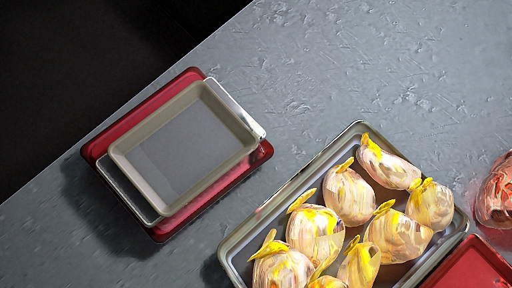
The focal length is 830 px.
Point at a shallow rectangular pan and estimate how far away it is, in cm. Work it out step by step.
Position in the image: (186, 126)
Edges: (133, 185), (230, 108)
Size in the image = √((230 - 133)² + (185 - 108)²) = 124 px
True size ≈ 27.2 cm
Depth = focal length · true size / size in the image = 830 · 27.2 / 124 = 182.1 cm
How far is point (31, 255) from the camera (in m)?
1.82
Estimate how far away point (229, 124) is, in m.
1.83
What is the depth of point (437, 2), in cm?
212.3
